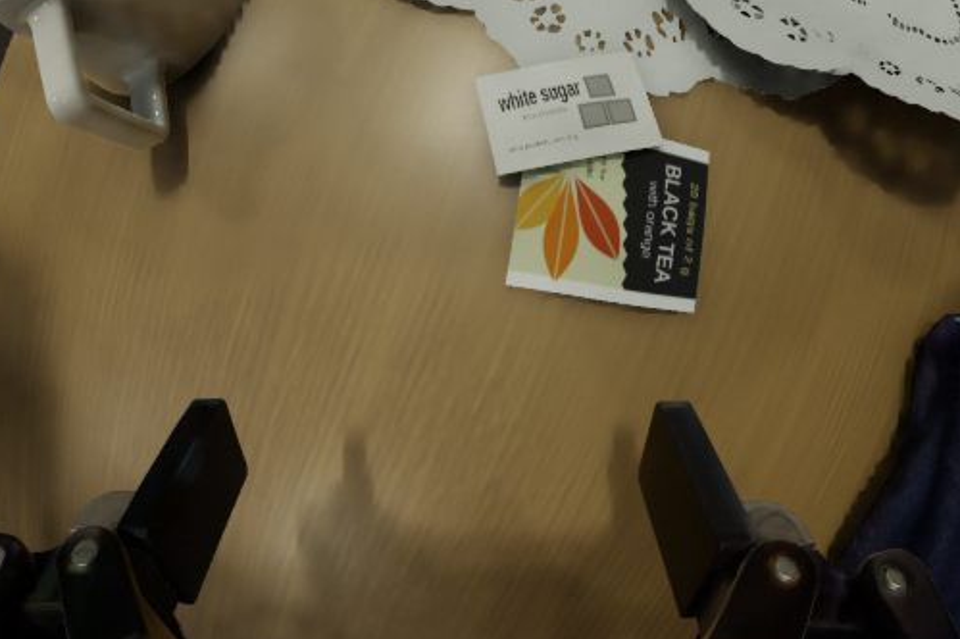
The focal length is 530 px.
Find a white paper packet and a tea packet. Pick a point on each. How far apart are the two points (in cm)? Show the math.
White paper packet: at (612, 97), depth: about 15.9 cm
Tea packet: at (637, 241), depth: about 16.4 cm
Difference in the image plane: about 4.8 cm
Depth difference = 16.4 - 15.9 = 0.5 cm
Straight-line distance = sqrt(difference in the image plane^2 + depth difference^2) = sqrt(4.8^2 + 0.5^2) = 4.8 cm
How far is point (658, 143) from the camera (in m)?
0.159
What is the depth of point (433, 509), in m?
0.182
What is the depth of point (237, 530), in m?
0.191
